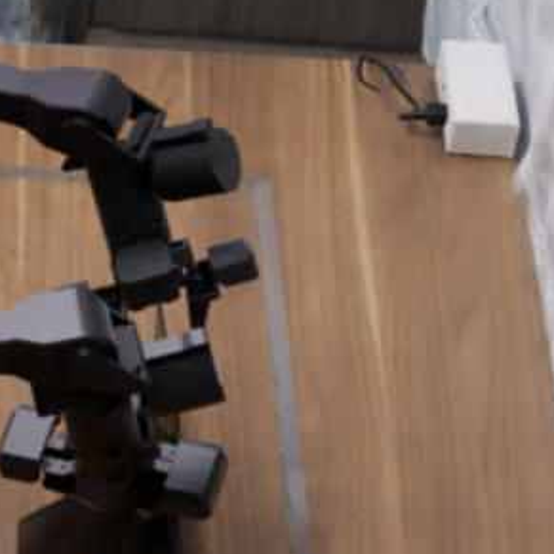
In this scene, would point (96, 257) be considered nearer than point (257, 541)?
No

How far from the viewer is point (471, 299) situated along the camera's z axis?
352.4 centimetres

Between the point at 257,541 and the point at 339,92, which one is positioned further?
the point at 339,92

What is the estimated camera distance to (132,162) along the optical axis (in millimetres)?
3040

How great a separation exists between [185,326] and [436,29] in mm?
690

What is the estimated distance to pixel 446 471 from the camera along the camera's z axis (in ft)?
10.933

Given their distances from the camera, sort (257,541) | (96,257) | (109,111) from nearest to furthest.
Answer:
(109,111) → (257,541) → (96,257)

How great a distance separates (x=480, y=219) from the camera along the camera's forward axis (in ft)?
11.877

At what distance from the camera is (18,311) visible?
9.180 feet

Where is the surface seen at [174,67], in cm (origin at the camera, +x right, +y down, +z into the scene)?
(-10.8, -22.0, 375.9)

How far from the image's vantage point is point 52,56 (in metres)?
3.752

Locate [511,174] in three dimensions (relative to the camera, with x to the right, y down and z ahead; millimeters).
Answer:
(242, -106, 3682)

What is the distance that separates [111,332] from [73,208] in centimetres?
77.9

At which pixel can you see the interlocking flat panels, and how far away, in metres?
(42,539), 3.098 metres

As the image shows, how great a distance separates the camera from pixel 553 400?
3.423 m

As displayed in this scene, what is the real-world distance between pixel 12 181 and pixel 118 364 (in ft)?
2.705

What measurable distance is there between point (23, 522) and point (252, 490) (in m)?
0.294

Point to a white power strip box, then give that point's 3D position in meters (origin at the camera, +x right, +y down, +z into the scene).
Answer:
[478,73], at (0.211, -0.213, 3.728)

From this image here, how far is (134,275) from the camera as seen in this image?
3.043 metres
